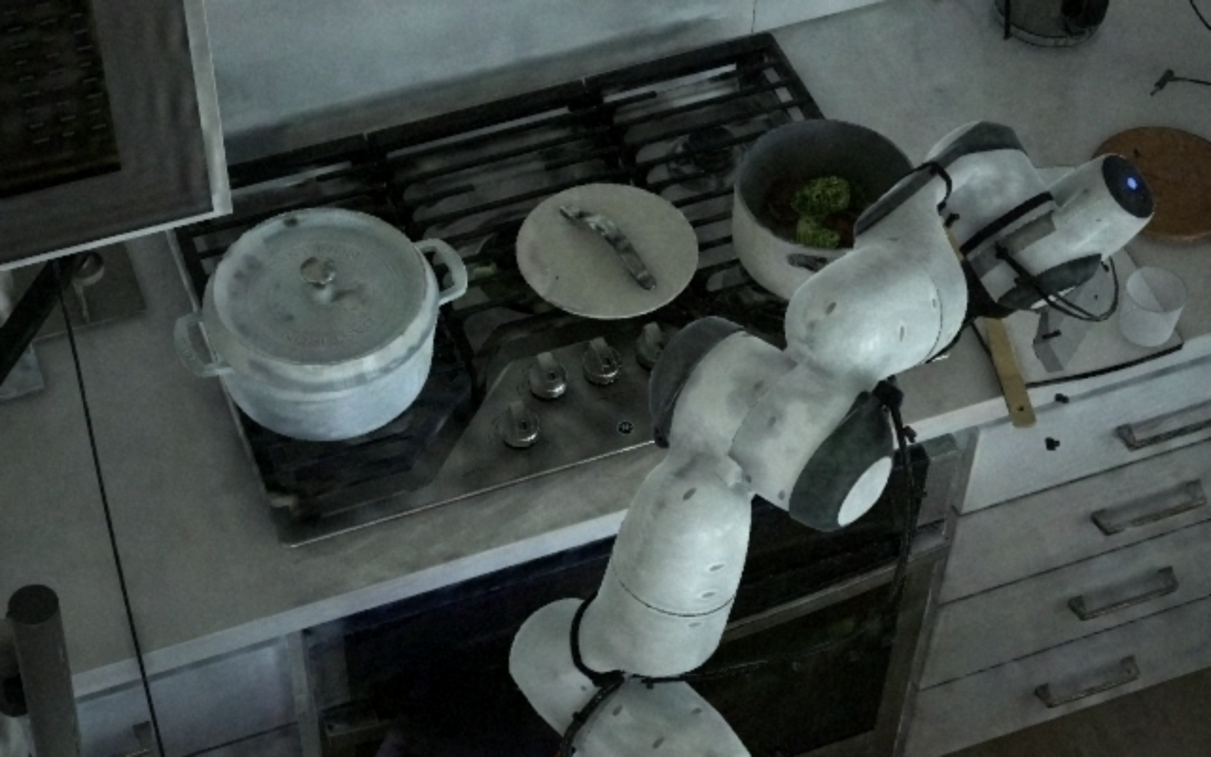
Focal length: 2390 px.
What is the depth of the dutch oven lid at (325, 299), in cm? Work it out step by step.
Actual size ~ 24.0 cm
Edges: (202, 299), (438, 299)
Size in pixels = 438 - 202 = 236 px
Distance from the camera = focal length * actual size / size in pixels = 2390 * 24.0 / 236 = 243.1 cm
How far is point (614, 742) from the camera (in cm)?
208.1
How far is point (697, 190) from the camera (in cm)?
281.5
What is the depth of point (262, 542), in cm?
246.2
